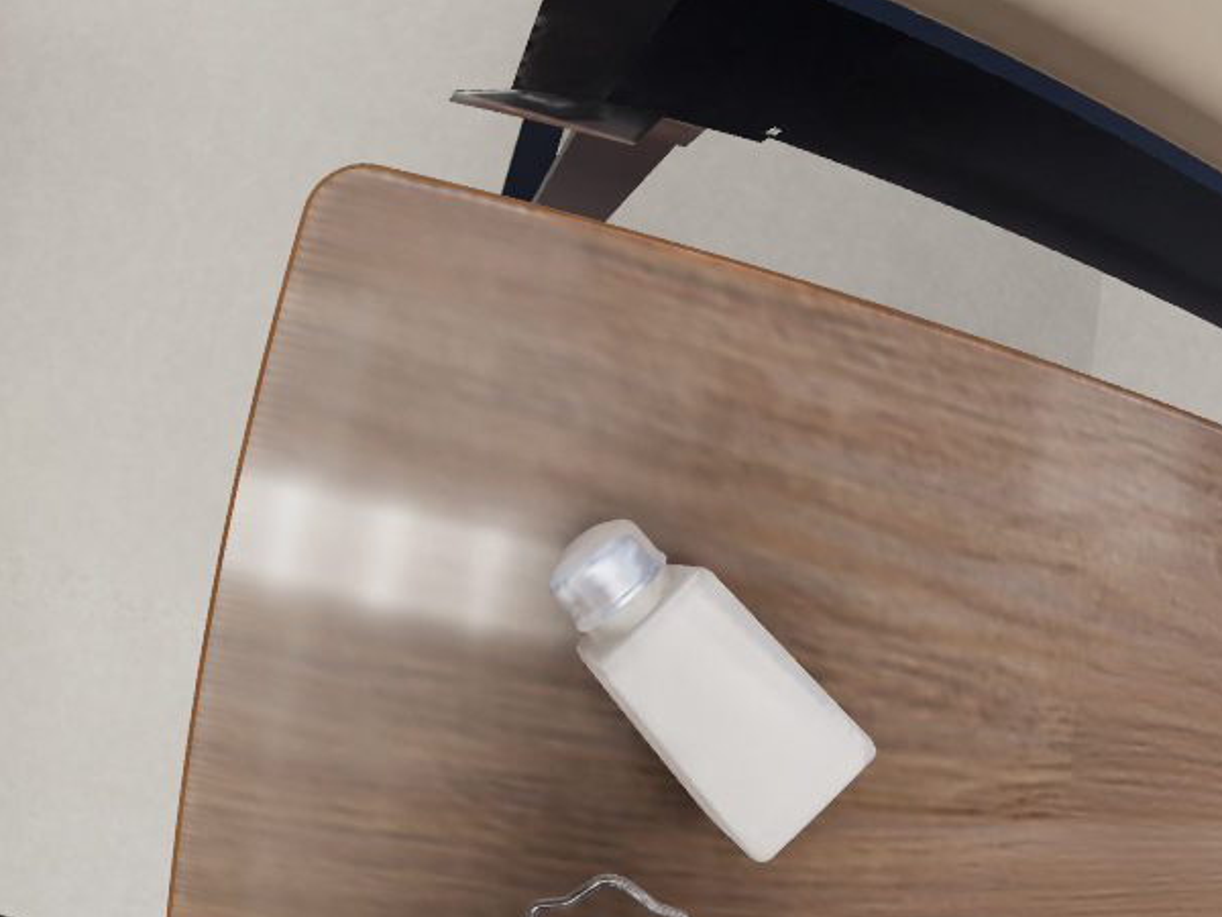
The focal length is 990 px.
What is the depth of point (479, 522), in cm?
21.9
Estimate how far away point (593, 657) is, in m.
0.205
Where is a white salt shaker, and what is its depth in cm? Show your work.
Location: (652, 665)
Endpoints: (568, 545), (821, 811)
Size in pixels = √((821 - 568)² + (811 - 545)²) = 367 px
Physical size ≈ 7.8 cm
Depth = focal length × physical size / size in pixels = 990 × 7.8 / 367 = 21.0 cm
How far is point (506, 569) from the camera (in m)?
0.220
